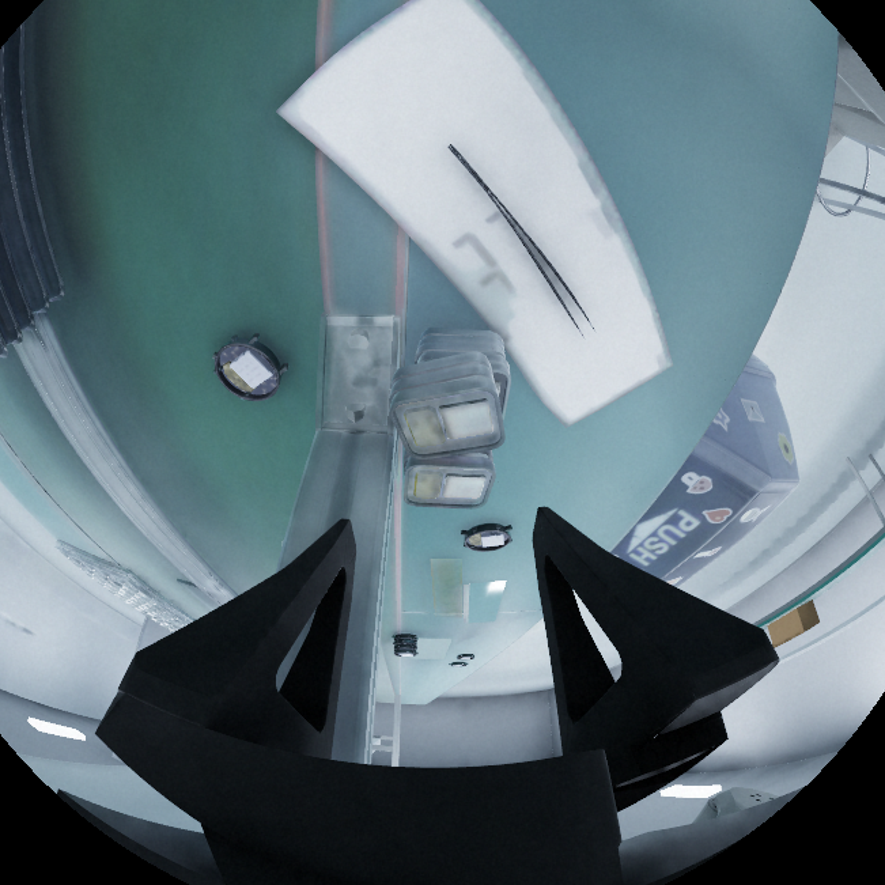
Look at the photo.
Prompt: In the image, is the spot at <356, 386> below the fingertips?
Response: No.

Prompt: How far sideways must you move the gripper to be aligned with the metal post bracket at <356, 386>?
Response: Close to 4.2 centimetres left.

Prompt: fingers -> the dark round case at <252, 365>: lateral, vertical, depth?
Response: 10.7 centimetres left, 1.5 centimetres up and 10.3 centimetres forward to reach the dark round case at <252, 365>.

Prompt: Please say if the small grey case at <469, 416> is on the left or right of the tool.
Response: My answer: right.

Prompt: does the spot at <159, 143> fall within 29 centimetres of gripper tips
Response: Yes.

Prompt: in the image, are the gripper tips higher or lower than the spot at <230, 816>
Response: In the image, the gripper tips appear higher than the spot at <230, 816>.

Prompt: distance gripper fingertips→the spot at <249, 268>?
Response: 15.6 centimetres, roughly.

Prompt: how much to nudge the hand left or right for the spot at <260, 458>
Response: Close to 13.8 centimetres left.

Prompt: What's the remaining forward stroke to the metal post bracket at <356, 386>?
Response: Estimated 9.0 centimetres.

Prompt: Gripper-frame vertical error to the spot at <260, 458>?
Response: For the arm to point straight at the spot at <260, 458>, its up/down shift in the tool frame is 7.6 centimetres down.

